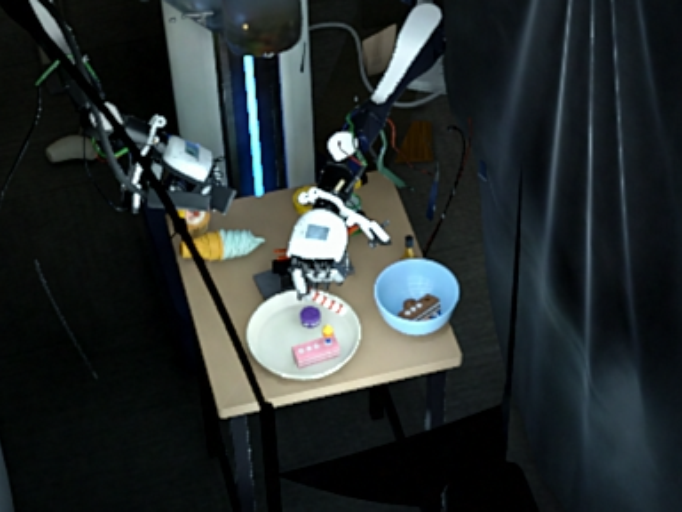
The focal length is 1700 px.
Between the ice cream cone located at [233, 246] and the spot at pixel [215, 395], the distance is one foot.
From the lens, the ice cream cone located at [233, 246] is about ten feet away.
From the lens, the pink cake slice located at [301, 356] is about ten feet away.
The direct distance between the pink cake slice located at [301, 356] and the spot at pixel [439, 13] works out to two feet.
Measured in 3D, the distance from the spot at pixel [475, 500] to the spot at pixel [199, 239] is three feet.
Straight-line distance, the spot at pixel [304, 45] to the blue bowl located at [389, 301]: two feet.
